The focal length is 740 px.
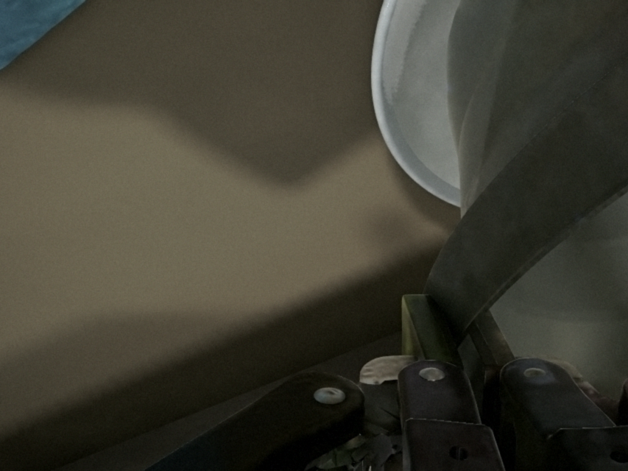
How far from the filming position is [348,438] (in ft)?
0.382

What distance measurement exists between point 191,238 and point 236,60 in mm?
105

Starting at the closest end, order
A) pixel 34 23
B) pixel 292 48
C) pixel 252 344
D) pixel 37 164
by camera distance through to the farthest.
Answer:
pixel 34 23 → pixel 292 48 → pixel 37 164 → pixel 252 344

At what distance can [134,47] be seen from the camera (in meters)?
0.253

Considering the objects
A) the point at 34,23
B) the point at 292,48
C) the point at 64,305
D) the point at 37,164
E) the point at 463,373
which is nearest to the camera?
the point at 463,373

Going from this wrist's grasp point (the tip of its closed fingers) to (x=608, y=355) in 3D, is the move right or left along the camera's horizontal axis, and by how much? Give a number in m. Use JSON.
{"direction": "right", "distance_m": 0.078}

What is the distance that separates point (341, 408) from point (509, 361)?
38 millimetres

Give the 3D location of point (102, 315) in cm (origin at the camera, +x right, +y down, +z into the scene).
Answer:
(-10.9, 4.1, 38.0)

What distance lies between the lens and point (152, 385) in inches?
17.78

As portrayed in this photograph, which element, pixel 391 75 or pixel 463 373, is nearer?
pixel 463 373

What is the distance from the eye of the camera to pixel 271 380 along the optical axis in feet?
1.560

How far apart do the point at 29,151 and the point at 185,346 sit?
0.567 feet

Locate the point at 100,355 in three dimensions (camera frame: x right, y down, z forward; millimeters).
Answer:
(-119, 67, 411)

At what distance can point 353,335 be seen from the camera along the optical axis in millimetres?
446

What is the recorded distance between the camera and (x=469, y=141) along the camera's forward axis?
0.195m

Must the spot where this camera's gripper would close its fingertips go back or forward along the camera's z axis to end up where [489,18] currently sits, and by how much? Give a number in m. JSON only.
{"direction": "forward", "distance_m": 0.021}

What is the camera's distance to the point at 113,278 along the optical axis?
1.169 feet

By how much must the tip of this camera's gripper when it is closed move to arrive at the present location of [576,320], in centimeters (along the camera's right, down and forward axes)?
(6.5, 0.8, 9.1)

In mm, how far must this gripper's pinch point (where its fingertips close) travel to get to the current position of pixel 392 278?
231

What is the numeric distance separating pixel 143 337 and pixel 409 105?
0.214 m

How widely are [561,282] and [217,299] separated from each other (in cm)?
18.6

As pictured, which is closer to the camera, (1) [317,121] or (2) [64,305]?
(1) [317,121]

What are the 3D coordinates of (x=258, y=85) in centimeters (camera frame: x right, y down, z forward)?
(-2.1, -5.6, 27.6)

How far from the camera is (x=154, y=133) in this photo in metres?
0.286

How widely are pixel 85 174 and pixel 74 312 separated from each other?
0.340ft

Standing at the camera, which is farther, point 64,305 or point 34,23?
point 64,305

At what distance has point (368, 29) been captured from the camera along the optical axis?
0.265m
